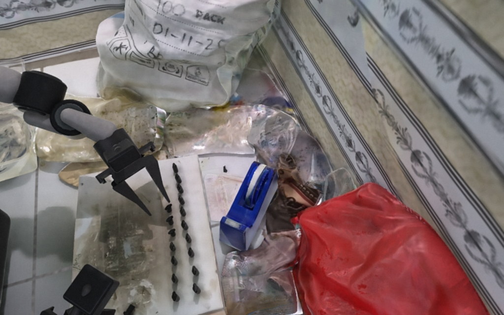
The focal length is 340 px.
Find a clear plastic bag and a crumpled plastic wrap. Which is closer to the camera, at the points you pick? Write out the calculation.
Clear plastic bag: pixel (229, 121), depth ≈ 85.2 cm
Crumpled plastic wrap: pixel (273, 255), depth ≈ 67.0 cm
Comparison: 67.0 < 85.2
Closer to the camera: crumpled plastic wrap
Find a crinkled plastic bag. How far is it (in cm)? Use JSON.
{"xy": [283, 131], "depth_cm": 80.2}
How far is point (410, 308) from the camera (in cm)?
46.0
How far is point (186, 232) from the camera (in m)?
0.606
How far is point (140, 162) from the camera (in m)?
0.551
